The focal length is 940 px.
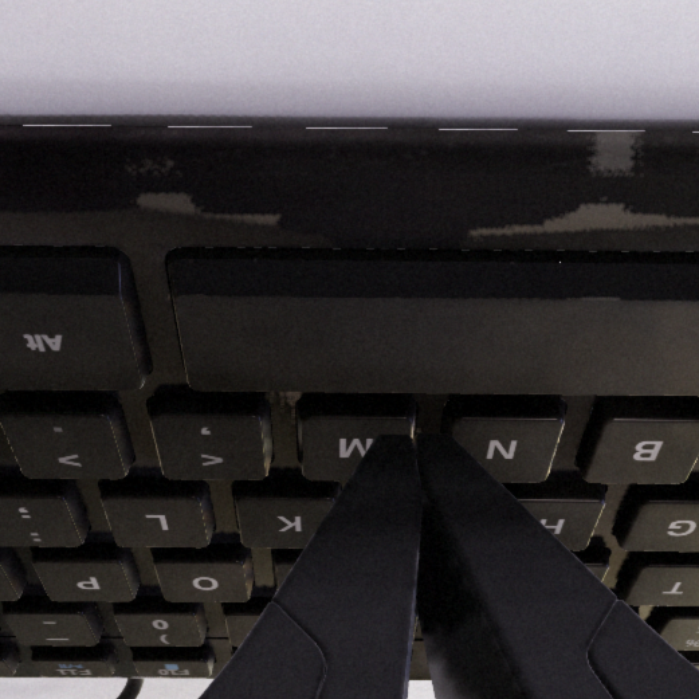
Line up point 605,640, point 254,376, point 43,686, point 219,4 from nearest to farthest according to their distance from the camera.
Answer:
point 605,640 < point 219,4 < point 254,376 < point 43,686

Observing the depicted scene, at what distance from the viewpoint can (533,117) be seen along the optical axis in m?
0.099

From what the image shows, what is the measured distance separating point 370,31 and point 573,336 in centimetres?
4.0

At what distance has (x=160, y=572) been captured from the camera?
14.7 cm

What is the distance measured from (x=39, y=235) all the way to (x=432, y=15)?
0.046 meters

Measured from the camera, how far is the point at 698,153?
0.093 m

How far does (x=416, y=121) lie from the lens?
0.099 m

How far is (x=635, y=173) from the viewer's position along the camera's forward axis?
0.307 ft

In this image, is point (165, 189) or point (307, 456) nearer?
point (165, 189)

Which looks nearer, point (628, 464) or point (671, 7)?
point (671, 7)

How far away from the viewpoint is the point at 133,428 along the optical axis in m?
0.123

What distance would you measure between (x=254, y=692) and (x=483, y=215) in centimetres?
5.4

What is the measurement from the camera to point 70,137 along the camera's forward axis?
0.092m

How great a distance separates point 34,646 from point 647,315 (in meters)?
0.132

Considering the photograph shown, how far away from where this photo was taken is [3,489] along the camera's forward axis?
0.429ft

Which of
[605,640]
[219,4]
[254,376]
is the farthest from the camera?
[254,376]

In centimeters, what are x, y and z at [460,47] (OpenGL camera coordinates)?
(1.1, 3.0, -9.1)

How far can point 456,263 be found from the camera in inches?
3.89

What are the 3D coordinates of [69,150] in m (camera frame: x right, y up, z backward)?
(-0.028, 0.020, -0.092)

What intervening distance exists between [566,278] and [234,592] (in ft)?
0.270

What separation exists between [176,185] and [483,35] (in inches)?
1.32

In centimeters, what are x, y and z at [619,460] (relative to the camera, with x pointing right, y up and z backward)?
(3.5, -1.5, -12.4)

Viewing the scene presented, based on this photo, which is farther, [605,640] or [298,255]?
[298,255]
